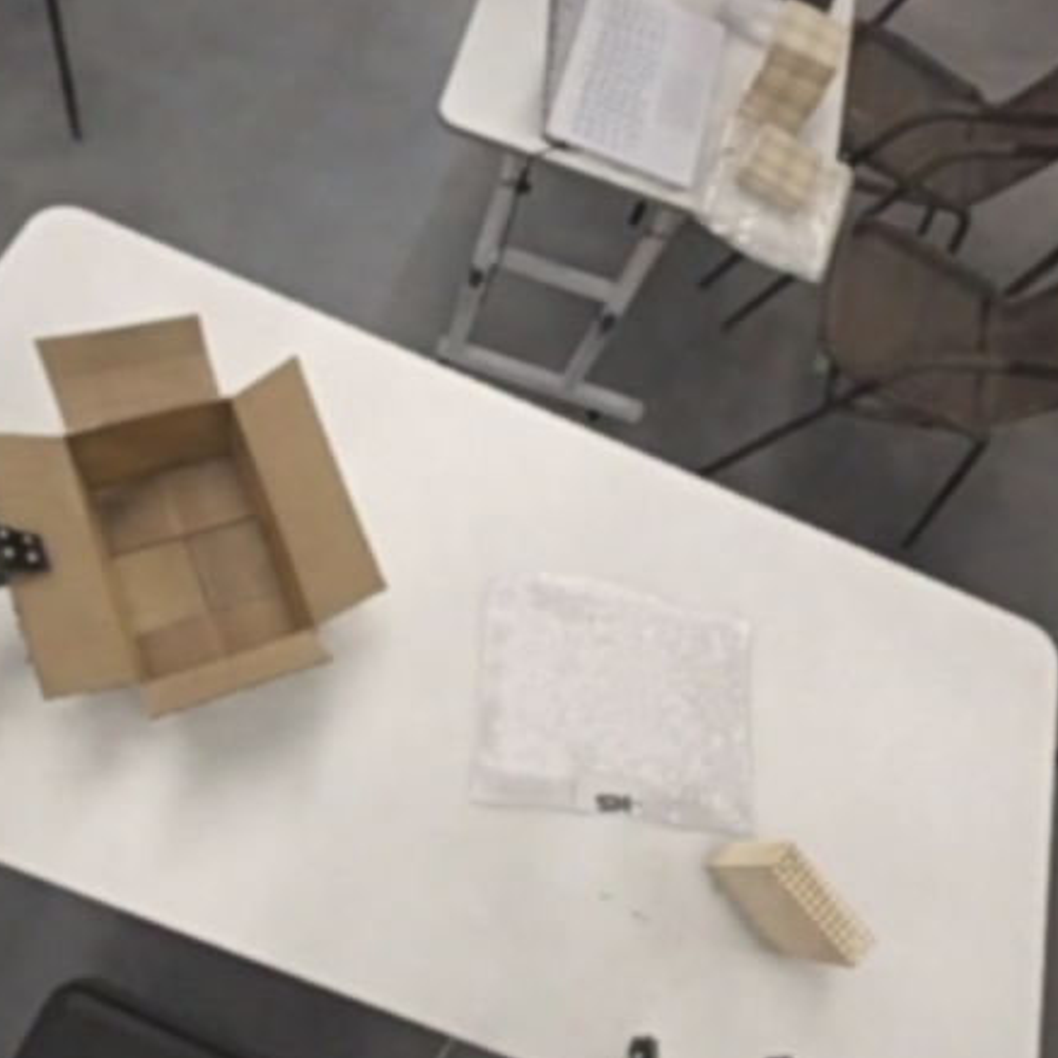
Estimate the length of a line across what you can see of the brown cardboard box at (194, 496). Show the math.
Actual size ≈ 22.4 cm
Opposite edges: (46, 545), (333, 451)
Apparent size = √((333 − 46)² + (545 − 451)²) = 302 px
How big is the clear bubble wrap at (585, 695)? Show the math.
Actual size ≈ 26.4 cm
Opposite edges: (483, 683), (746, 714)
Apparent size = √((746 − 483)² + (714 − 683)²) = 265 px
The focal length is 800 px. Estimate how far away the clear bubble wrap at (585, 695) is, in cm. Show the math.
Distance from the camera = focal length × actual size ÷ apparent size = 800 × 26.4 ÷ 265 = 79.7 cm
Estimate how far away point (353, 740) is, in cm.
70.2
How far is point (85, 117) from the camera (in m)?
1.832
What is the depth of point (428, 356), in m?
1.798
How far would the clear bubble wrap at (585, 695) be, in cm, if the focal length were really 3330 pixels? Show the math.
Distance from the camera = focal length × actual size ÷ apparent size = 3330 × 26.4 ÷ 265 = 331.7 cm
